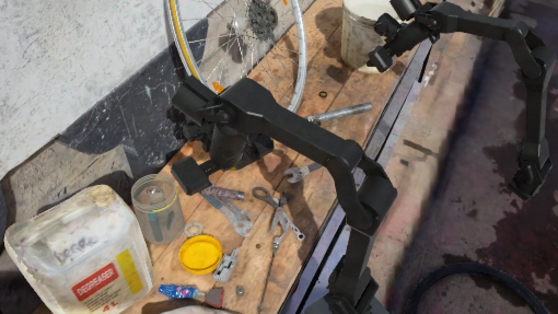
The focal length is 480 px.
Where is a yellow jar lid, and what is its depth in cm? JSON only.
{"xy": [210, 252], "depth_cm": 105.5}
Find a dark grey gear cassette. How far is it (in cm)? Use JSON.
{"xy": [262, 20], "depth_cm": 117.8}
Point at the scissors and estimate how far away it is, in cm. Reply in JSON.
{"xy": [272, 202], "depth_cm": 114.5}
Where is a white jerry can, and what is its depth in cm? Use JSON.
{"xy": [109, 268], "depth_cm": 83.0}
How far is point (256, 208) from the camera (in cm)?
115.2
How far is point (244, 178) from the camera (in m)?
1.21
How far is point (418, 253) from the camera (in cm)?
224.3
